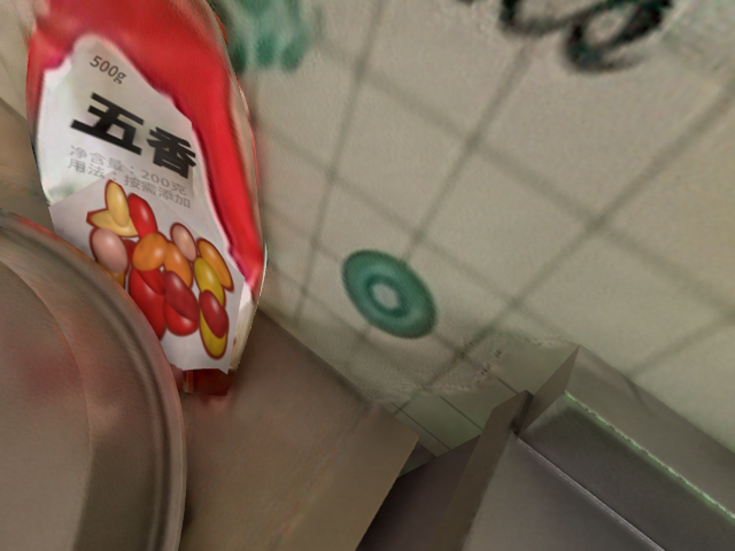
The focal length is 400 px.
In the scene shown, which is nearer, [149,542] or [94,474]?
[94,474]

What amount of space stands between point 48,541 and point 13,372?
68 mm

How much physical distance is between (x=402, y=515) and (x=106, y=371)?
192 mm

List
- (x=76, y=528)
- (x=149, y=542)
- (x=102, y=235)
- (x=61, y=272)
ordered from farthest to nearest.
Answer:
(x=102, y=235)
(x=61, y=272)
(x=149, y=542)
(x=76, y=528)

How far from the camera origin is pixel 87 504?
0.544 feet

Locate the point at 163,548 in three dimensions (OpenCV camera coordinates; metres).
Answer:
(-0.100, 0.133, 0.196)

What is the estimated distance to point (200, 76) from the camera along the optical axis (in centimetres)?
18.5

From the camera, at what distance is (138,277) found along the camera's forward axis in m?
0.264

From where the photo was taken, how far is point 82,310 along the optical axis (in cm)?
22.0

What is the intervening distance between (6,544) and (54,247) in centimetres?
16.4

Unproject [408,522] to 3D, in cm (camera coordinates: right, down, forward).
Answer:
(2.4, 14.4, 23.4)

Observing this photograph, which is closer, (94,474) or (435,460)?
(94,474)

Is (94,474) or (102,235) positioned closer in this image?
(94,474)

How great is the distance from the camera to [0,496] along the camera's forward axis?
0.486ft

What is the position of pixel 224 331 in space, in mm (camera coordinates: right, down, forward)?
(-95, 37, 267)

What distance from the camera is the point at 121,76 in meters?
0.221

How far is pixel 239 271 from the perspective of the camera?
0.853 ft

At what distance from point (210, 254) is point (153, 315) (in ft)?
0.174

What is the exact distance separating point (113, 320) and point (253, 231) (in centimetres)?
9.7

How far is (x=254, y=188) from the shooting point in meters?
0.222

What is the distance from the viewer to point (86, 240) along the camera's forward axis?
0.867ft

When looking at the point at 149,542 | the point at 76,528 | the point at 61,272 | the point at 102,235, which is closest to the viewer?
the point at 76,528

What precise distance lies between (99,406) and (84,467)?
2.8 centimetres
